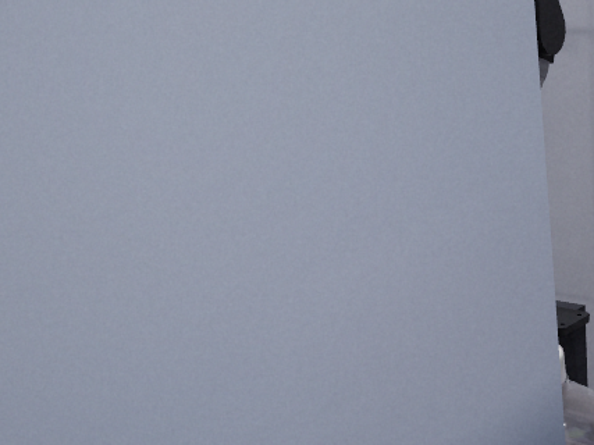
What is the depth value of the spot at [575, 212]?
2.04 metres
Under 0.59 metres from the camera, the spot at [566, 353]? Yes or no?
no
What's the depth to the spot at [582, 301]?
2.08 metres
